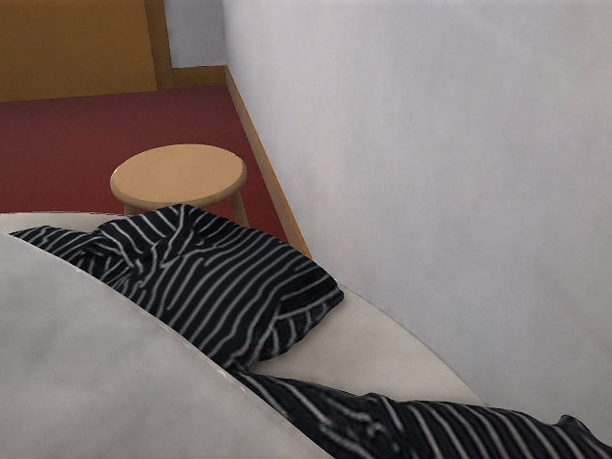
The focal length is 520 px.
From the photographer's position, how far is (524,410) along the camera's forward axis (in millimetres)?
572

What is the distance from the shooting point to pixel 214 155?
1.312m

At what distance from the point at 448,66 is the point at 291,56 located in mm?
879

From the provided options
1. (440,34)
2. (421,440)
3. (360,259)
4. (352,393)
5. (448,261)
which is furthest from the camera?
(360,259)

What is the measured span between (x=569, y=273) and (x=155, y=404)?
1.239 ft

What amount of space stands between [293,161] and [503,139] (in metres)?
1.088

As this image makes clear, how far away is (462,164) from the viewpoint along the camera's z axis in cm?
63.1

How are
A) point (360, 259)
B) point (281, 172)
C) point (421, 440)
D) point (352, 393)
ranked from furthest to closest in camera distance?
1. point (281, 172)
2. point (360, 259)
3. point (352, 393)
4. point (421, 440)

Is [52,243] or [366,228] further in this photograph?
[366,228]

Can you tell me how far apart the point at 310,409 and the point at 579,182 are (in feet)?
0.997

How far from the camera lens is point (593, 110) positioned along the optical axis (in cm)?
42.3

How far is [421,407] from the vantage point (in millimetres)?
319

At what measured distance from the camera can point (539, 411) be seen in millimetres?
545

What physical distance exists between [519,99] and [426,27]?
0.708 feet

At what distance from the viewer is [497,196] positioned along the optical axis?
568 millimetres

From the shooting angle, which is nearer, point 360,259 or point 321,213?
point 360,259

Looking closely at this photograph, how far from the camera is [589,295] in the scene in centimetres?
45.4

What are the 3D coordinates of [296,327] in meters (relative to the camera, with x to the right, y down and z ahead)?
(-0.007, 0.071, 0.381)

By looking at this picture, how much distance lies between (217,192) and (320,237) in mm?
340

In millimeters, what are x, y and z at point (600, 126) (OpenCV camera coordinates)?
(234, -82, 418)

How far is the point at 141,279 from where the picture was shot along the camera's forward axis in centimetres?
41.8

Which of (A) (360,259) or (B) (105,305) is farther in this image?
(A) (360,259)

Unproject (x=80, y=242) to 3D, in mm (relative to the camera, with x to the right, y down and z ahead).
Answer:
(-201, 11, 463)
